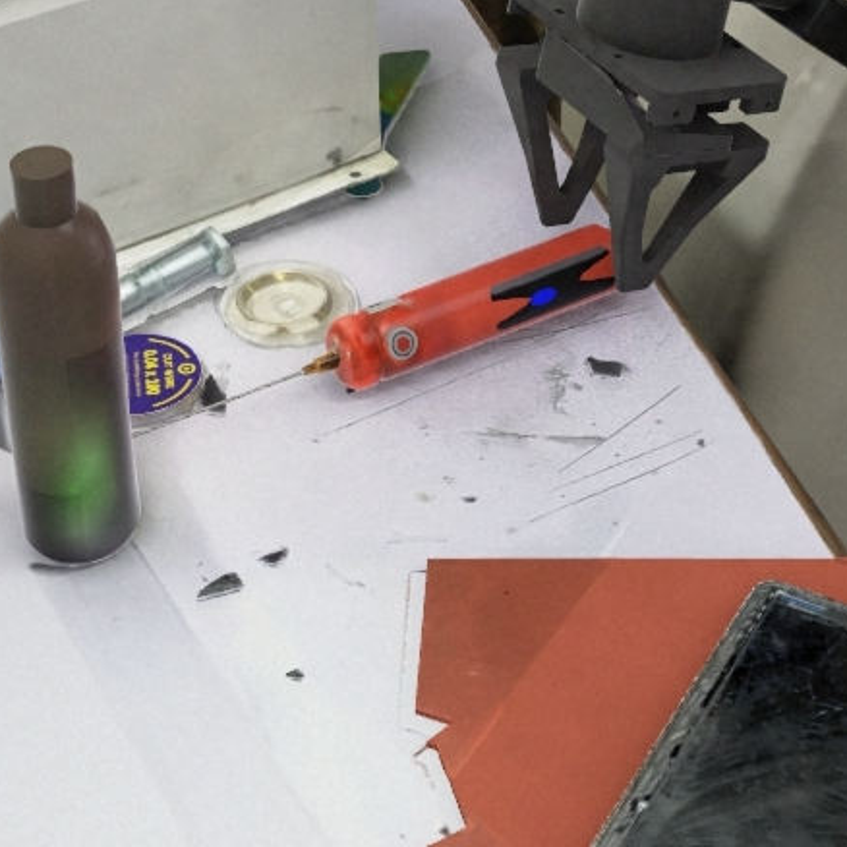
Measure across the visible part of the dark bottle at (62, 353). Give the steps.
Physical size: about 4.1 cm
Edges: (0, 361), (123, 346)
Size in the image = sqrt((123 - 0)^2 + (361 - 346)^2) = 124 px
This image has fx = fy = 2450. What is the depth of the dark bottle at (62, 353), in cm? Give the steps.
Depth = focal length * physical size / size in the image = 2450 * 4.1 / 124 = 81.0 cm
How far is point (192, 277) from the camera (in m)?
0.966
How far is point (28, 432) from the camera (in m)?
0.823
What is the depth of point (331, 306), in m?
0.974
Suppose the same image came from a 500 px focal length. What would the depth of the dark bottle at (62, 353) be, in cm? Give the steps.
Depth = focal length * physical size / size in the image = 500 * 4.1 / 124 = 16.5 cm
